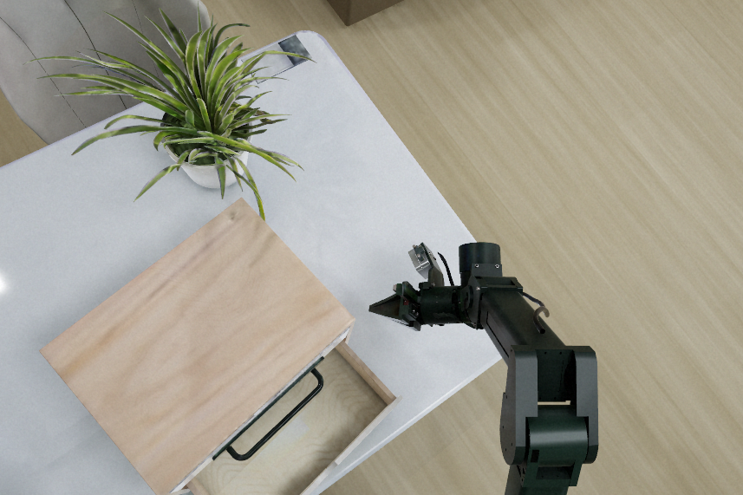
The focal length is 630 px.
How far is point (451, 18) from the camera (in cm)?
237.2
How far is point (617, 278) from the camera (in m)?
2.089
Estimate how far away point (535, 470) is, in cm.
62.2
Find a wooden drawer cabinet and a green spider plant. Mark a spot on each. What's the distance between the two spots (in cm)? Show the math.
Wooden drawer cabinet: at (220, 373), depth ≈ 88.3 cm
Green spider plant: at (204, 122), depth ≈ 105.3 cm
Difference across the image ≈ 38.3 cm
Depth difference = 105.3 − 88.3 = 17.0 cm
Total distance = √(difference across the image² + depth difference²) = √(38.3² + 17.0²) = 41.9 cm
